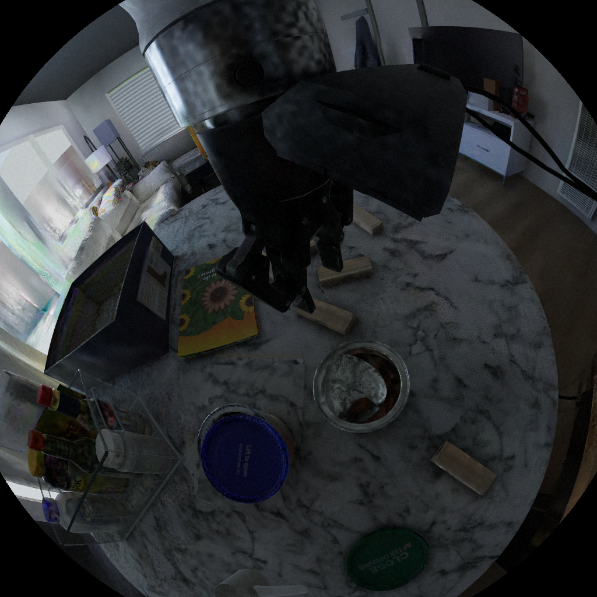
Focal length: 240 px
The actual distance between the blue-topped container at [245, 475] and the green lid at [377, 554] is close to 16.5 cm.
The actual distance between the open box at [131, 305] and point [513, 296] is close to 55.6 cm.
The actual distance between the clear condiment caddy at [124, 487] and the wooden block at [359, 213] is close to 52.9 cm.
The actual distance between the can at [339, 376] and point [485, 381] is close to 17.5 cm.
